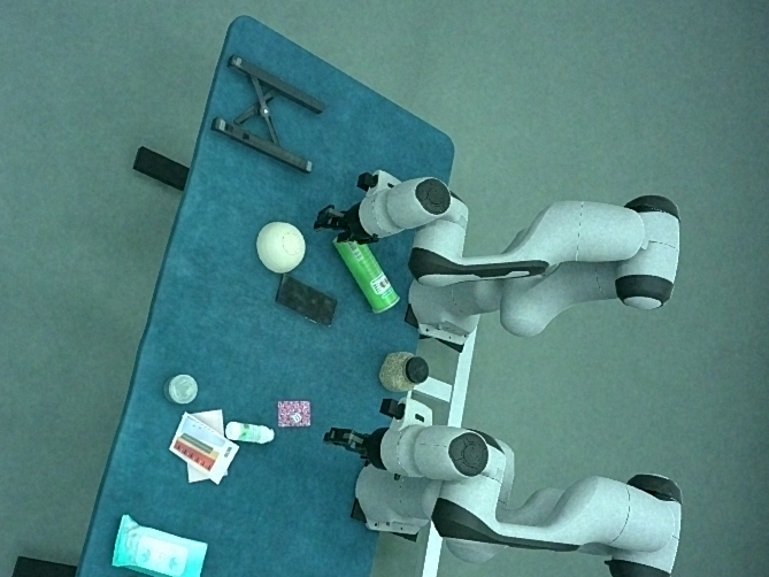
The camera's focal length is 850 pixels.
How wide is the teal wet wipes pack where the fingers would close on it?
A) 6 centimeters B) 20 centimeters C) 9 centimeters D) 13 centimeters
C) 9 centimeters
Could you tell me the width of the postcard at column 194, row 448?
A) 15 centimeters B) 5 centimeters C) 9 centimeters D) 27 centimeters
C) 9 centimeters
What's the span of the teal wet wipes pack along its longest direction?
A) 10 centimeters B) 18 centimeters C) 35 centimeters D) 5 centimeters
B) 18 centimeters
